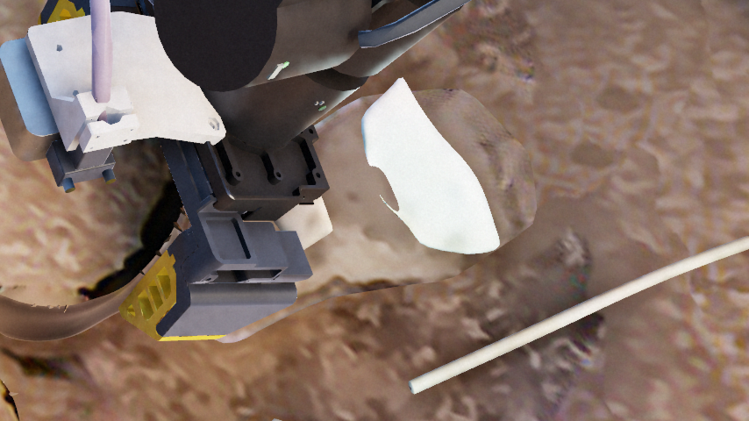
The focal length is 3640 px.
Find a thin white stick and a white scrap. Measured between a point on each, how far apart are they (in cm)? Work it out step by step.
Thin white stick: pixel (595, 306), depth ≈ 154.1 cm
White scrap: pixel (440, 188), depth ≈ 155.1 cm
Gap across the image ≈ 8.2 cm
Depth gap = 155.1 - 154.1 = 1.0 cm
Total distance = sqrt(gap across the image^2 + depth gap^2) = sqrt(8.2^2 + 1.0^2) = 8.3 cm
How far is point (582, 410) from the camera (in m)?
1.529
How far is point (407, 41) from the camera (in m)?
1.368
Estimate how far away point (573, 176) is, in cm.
156.5
